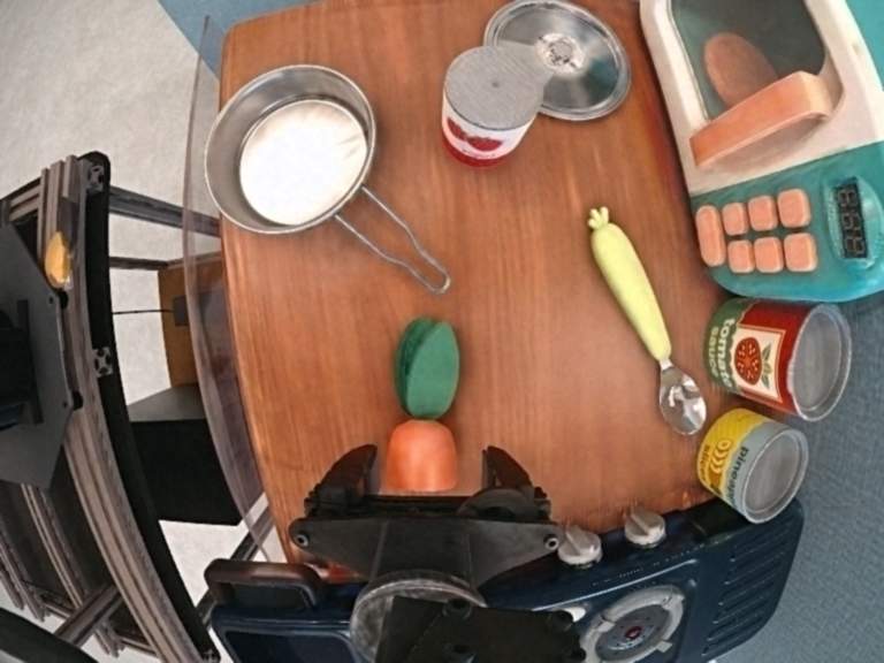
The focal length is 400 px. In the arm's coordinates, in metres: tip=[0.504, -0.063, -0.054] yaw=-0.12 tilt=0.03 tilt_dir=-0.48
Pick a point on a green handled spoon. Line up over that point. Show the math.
Green handled spoon: pixel (687, 413)
Where the gripper would land: (430, 442)
Offset right in the picture ~ 0.167 m
Offset up in the picture ~ 0.012 m
Picture right, in the arm's axes = (cos(yaw), sin(yaw)) = (cos(-0.12), sin(-0.12)) = (0.993, -0.120)
Picture up, in the arm's axes = (-sin(yaw), cos(yaw)) = (0.120, 0.993)
Move = offset right * picture right + offset up * picture up = 0.167 * (0.993, -0.120) + 0.012 * (0.120, 0.993) = (0.167, -0.008) m
Goal = tip + move = (0.504, -0.063) + (0.167, -0.008) = (0.671, -0.071) m
Distance to move = sqrt(0.167**2 + (-0.008)**2) = 0.167 m
Lined up already (within 0.02 m)? 0.167 >= 0.02, so no
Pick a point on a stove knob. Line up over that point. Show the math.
Stove knob: pixel (645, 525)
Where the gripper would land: (430, 442)
Offset right in the picture ~ 0.137 m
Offset up in the picture ~ -0.058 m
Picture right, in the arm's axes = (cos(yaw), sin(yaw)) = (cos(-0.12), sin(-0.12)) = (0.993, -0.120)
Picture up, in the arm's axes = (-sin(yaw), cos(yaw)) = (0.120, 0.993)
Move = offset right * picture right + offset up * picture up = 0.137 * (0.993, -0.120) + (-0.058) * (0.120, 0.993) = (0.129, -0.074) m
Goal = tip + move = (0.504, -0.063) + (0.129, -0.074) = (0.633, -0.137) m
Distance to move = sqrt(0.129**2 + (-0.074)**2) = 0.149 m
Lined up already (within 0.02 m)? 0.149 >= 0.02, so no
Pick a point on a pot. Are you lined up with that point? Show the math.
Pot: pixel (309, 128)
Where the gripper would land: (430, 442)
Offset right in the picture ~ -0.073 m
Offset up in the picture ~ 0.186 m
Picture right, in the arm's axes = (cos(yaw), sin(yaw)) = (cos(-0.12), sin(-0.12)) = (0.993, -0.120)
Picture up, in the arm's axes = (-sin(yaw), cos(yaw)) = (0.120, 0.993)
Move = offset right * picture right + offset up * picture up = -0.073 * (0.993, -0.120) + 0.186 * (0.120, 0.993) = (-0.050, 0.193) m
Goal = tip + move = (0.504, -0.063) + (-0.050, 0.193) = (0.454, 0.130) m
Distance to move = sqrt((-0.050)**2 + 0.193**2) = 0.199 m
Lined up (within 0.02 m)? 0.199 >= 0.02, so no
